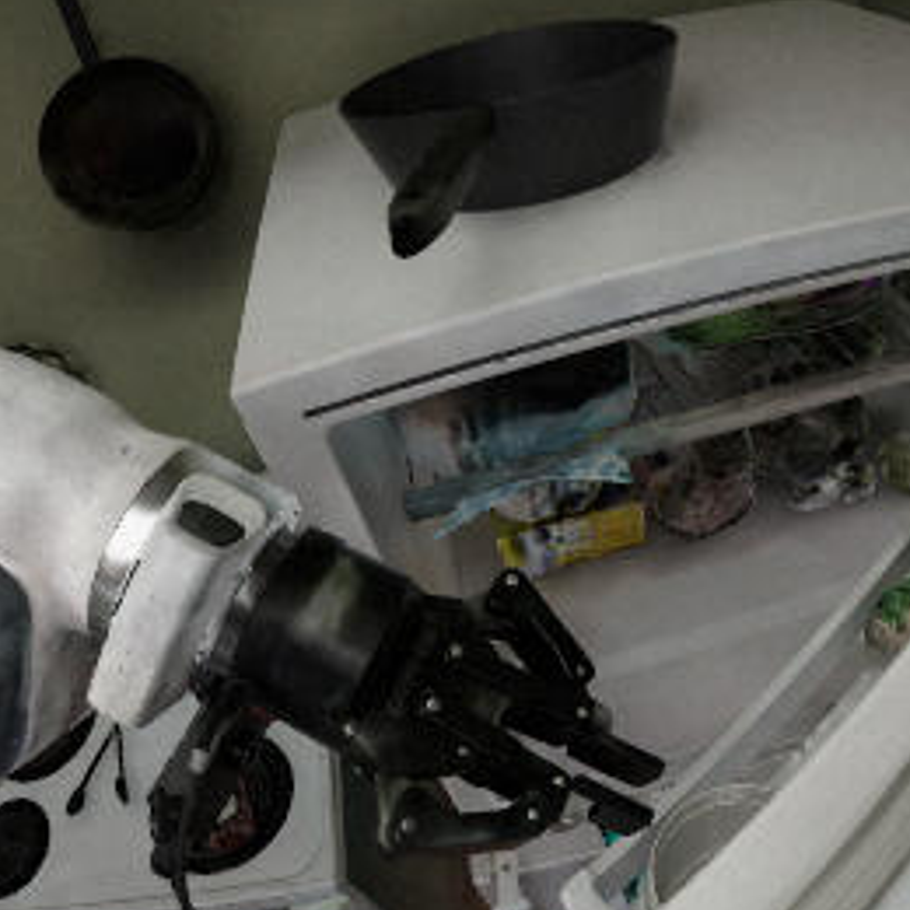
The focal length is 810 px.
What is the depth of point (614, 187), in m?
0.490
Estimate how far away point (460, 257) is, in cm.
46.9
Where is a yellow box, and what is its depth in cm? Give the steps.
Location: (565, 540)
Endpoints: (500, 545), (643, 509)
Size in the image = √((643 − 500)² + (545 − 509)²) = 147 px
Physical size ≈ 16.8 cm
Depth = focal length × physical size ÷ size in the image = 810 × 16.8 ÷ 147 = 92.6 cm
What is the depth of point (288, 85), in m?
0.962
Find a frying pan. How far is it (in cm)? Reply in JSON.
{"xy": [565, 138], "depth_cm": 44.6}
